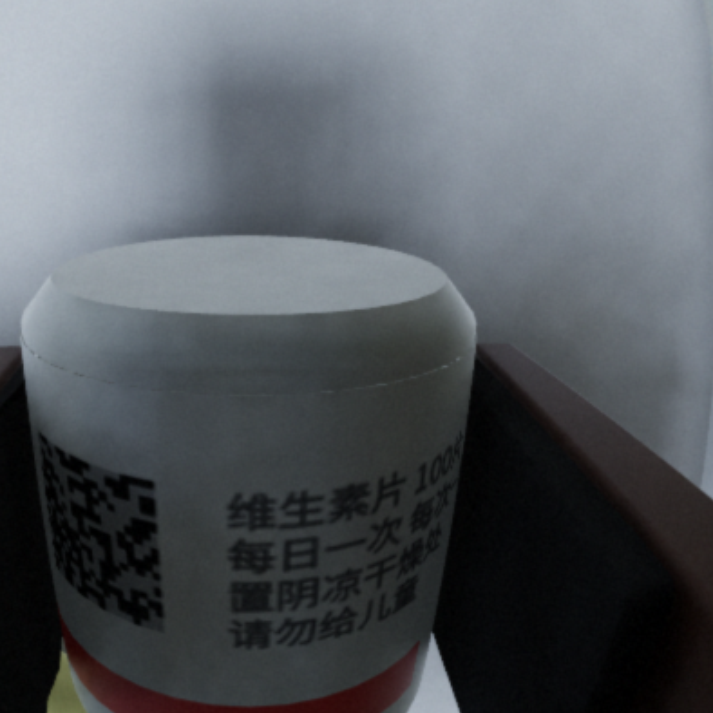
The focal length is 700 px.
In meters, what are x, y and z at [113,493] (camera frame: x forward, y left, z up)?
(0.042, 0.015, -0.009)

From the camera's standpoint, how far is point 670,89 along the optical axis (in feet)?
0.28

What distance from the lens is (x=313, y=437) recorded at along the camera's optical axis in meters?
0.04

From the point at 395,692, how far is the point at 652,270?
0.226 ft

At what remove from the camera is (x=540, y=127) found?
0.09 metres

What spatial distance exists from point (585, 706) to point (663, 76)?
83mm

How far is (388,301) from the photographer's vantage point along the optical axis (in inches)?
1.76

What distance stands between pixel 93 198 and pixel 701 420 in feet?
0.31

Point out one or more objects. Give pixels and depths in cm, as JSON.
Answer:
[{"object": "white pill bottle", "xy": [277, 388], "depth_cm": 3.9}]

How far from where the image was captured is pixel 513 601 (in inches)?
1.76

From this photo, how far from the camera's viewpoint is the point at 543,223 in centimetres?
9.0

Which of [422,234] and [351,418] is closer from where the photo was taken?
[351,418]

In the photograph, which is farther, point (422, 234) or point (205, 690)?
point (422, 234)

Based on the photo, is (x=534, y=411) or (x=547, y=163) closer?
(x=534, y=411)

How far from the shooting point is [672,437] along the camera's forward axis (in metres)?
0.10

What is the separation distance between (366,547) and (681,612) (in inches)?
0.84

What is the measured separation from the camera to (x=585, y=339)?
9.6 centimetres

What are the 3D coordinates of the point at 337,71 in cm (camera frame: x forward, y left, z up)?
(8.0, 0.1, 3.4)
